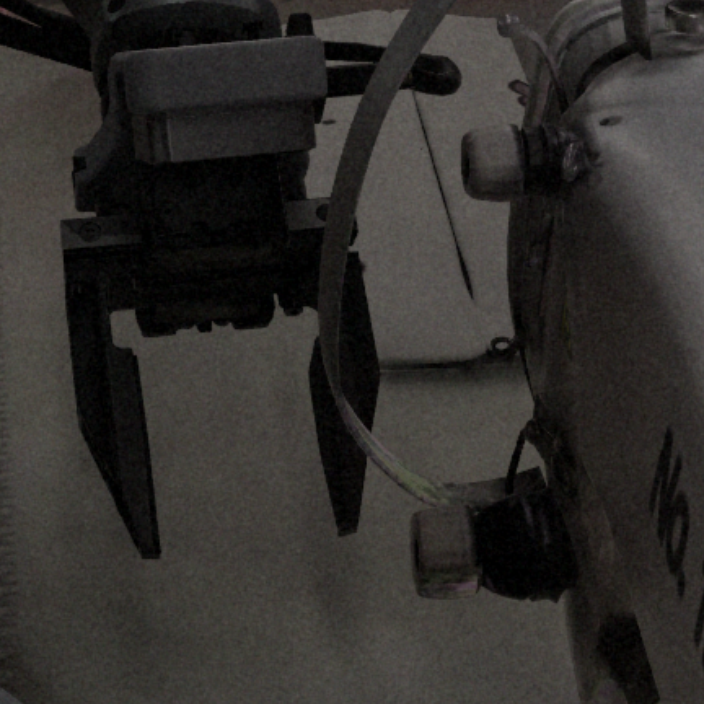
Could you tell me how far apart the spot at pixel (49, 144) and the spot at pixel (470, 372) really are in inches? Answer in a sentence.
The direct distance between the spot at pixel (49, 144) and the spot at pixel (470, 372) works out to 9.3 inches.
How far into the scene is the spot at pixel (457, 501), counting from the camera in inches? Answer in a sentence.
As far as I can tell, the spot at pixel (457, 501) is 20.1 inches from the camera.
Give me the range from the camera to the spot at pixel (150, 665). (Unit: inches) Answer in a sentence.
The depth of the spot at pixel (150, 665) is 26.3 inches.
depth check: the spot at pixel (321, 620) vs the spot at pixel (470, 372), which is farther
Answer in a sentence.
Out of the spot at pixel (321, 620) and the spot at pixel (470, 372), the one further from the camera is the spot at pixel (470, 372).
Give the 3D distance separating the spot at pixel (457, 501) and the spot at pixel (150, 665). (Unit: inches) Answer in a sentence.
Measured in 3D, the distance from the spot at pixel (457, 501) to the spot at pixel (150, 665) is 7.2 inches.
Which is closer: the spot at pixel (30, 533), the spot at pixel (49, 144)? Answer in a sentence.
The nearer to the camera, of the spot at pixel (30, 533) and the spot at pixel (49, 144), is the spot at pixel (30, 533).
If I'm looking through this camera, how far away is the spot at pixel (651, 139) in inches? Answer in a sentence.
The depth of the spot at pixel (651, 139) is 17.1 inches.
